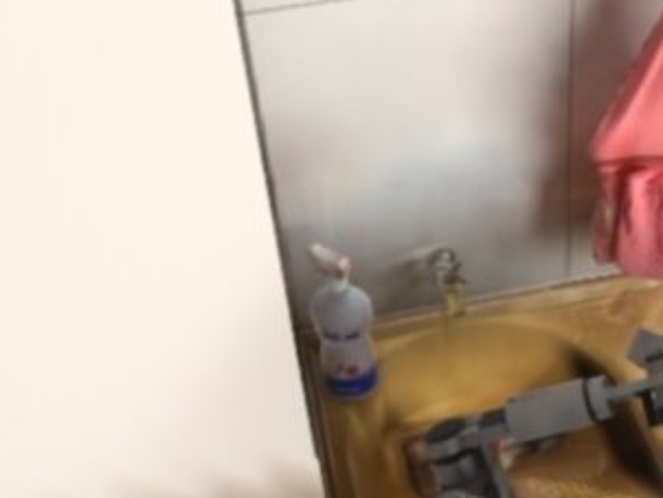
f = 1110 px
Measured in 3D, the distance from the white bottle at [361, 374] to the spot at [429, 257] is 0.21 m.
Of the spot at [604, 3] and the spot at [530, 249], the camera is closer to the spot at [604, 3].
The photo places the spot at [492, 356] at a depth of 1.84 m.
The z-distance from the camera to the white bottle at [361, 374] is 1.69 m.
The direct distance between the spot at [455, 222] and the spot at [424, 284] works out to 0.13 m.
